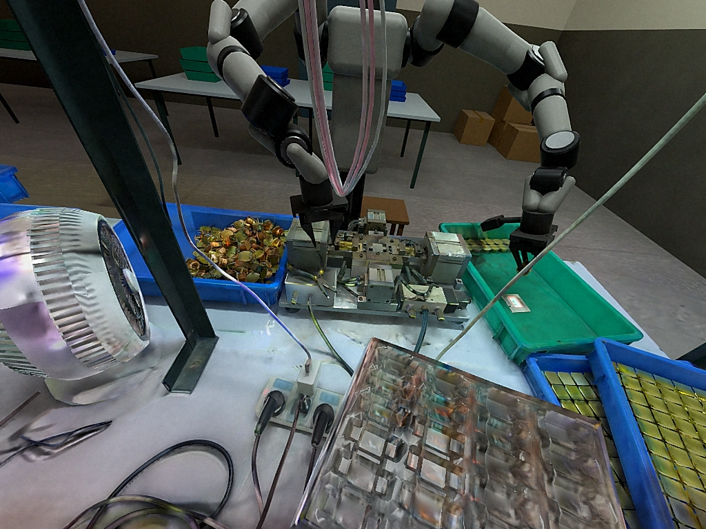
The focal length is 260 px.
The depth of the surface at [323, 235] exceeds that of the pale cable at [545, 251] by twenty-three centimetres.
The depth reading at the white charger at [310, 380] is forty-two centimetres.
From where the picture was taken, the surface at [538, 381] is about fifty centimetres away.
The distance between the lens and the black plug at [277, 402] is forty-two centimetres.
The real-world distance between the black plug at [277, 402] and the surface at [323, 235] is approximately thirty-five centimetres.
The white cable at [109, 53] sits twenty-five centimetres from the camera.
